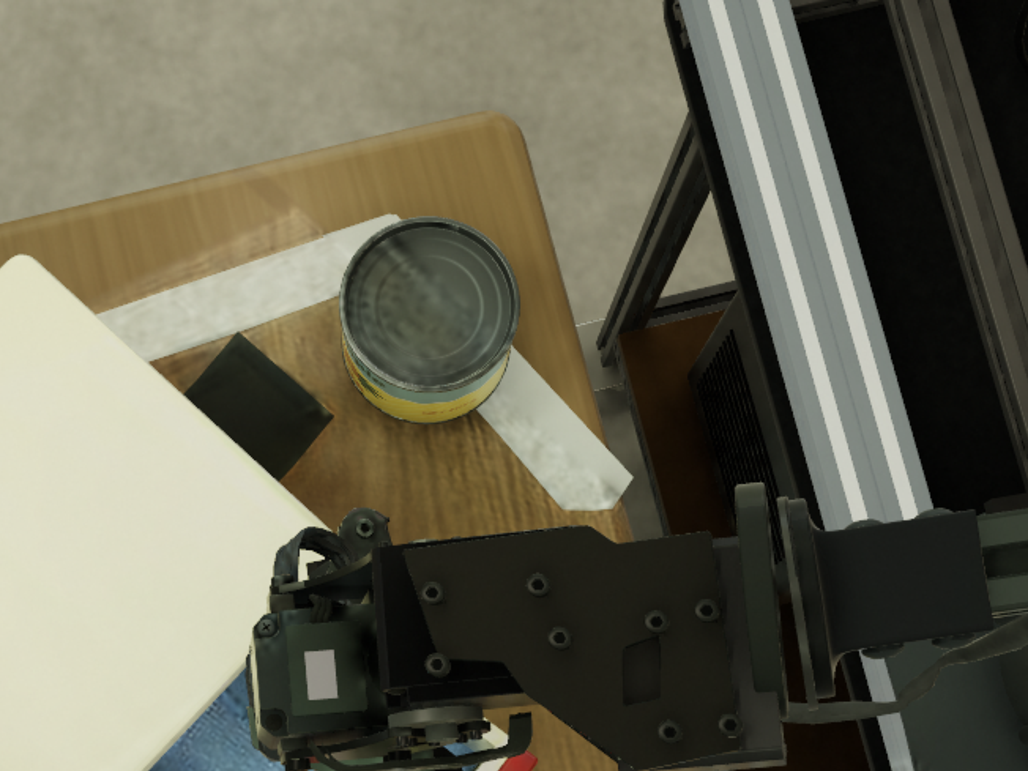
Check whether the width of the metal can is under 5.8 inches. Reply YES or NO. YES
